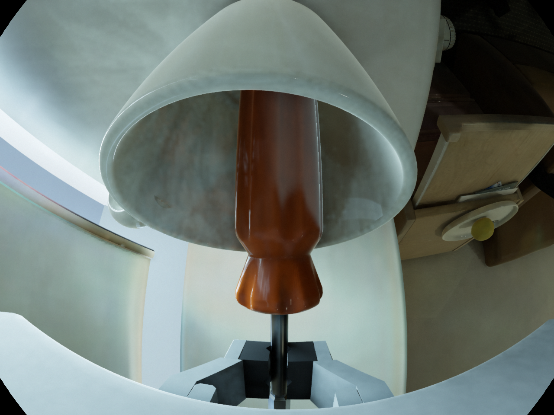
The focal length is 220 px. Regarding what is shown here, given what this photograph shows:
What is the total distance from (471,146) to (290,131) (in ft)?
1.282

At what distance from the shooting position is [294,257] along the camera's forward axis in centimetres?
6.6

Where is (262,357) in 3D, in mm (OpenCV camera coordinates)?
(-5, 49, 61)

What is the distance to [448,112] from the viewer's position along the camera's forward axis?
510 millimetres

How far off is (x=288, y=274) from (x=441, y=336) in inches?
44.61

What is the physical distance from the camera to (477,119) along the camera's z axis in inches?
8.64

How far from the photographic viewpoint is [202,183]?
0.105 metres

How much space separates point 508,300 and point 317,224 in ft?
4.456

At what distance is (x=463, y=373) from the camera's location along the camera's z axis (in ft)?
0.089

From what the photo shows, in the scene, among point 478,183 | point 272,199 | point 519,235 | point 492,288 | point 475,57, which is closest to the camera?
point 272,199

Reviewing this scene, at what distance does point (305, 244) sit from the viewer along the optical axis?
0.065 m

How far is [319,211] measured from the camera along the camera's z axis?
0.223ft

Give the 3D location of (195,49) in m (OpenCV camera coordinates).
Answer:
(-0.015, -0.030, 0.033)

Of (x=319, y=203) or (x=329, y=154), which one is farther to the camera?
(x=329, y=154)

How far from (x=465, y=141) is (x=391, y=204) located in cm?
34.7

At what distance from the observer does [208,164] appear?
11.0 centimetres

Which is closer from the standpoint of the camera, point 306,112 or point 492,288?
point 306,112
